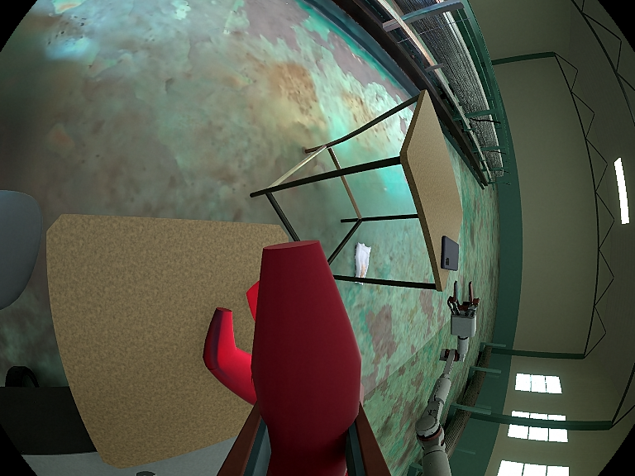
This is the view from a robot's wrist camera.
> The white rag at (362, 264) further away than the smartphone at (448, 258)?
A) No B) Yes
B
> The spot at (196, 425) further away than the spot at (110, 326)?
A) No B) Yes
B
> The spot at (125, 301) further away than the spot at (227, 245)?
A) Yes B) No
B
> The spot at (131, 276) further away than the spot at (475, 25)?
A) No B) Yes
A
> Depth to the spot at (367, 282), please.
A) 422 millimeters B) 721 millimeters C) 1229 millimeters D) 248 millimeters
B
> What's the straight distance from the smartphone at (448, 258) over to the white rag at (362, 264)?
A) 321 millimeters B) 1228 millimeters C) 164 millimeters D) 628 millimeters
D
